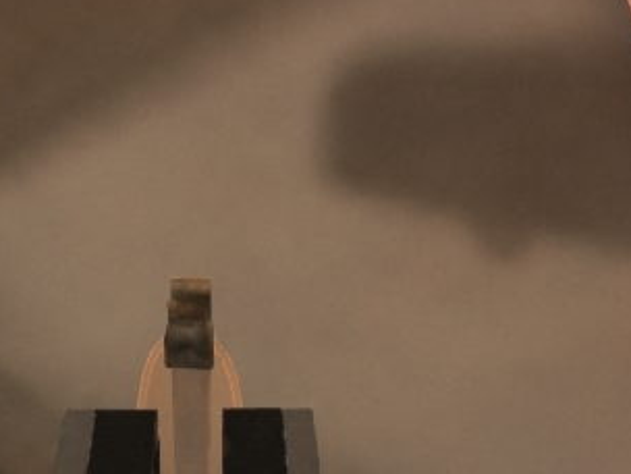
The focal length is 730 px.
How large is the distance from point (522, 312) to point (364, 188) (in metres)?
0.059

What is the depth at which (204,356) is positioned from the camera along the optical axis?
0.116 meters

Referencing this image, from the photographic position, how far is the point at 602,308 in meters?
0.205

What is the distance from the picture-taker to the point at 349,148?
0.592 feet

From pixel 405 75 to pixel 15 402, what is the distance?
0.717 feet

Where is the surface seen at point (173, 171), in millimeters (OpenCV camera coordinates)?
(-39, -18, 193)

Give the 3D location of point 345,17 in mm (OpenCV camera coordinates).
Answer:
(6, -47, 157)

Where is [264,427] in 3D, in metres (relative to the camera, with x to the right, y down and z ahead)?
(-0.008, 0.029, 0.114)

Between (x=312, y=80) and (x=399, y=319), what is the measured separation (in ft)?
0.271

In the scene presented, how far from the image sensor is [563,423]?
241 millimetres

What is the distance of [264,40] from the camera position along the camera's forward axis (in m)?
0.163

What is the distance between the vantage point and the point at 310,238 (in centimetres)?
20.3

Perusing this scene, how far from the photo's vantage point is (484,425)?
248mm

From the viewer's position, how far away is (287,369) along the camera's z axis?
0.804 feet

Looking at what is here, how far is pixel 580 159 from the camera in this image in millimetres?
174
